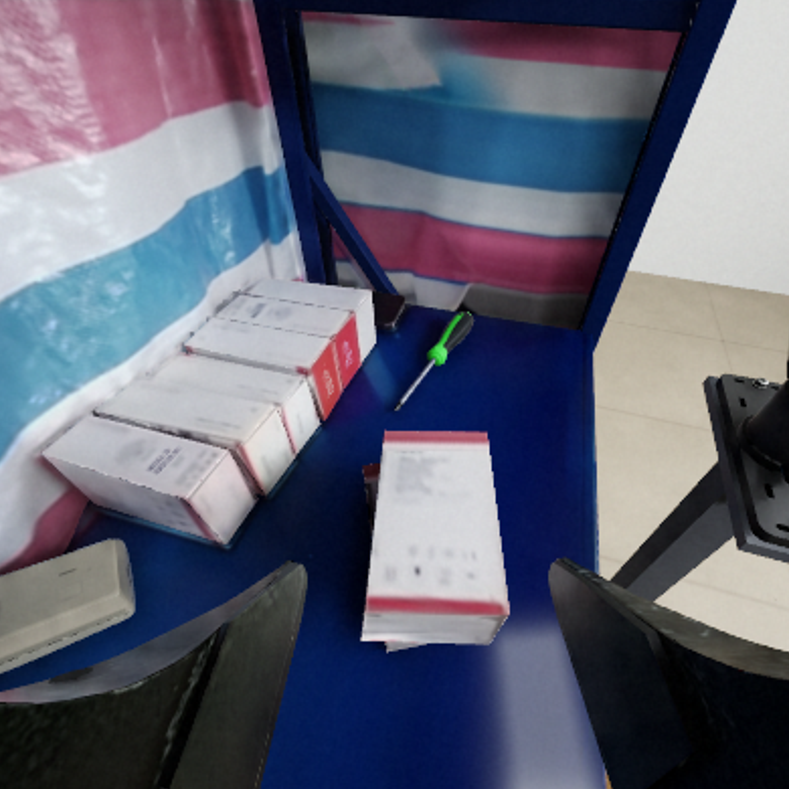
Question: Looking at the white box at (x=427, y=504), how wide is it?
Answer: Best guess: 7.0 cm.

Question: Let me know the depth of the box at (x=181, y=415).
Answer: It's roughly 31.9 cm from the lens.

Question: distance from the white box at (x=427, y=504) to the box at (x=181, y=415)?
Answer: Somewhere around 21.4 cm.

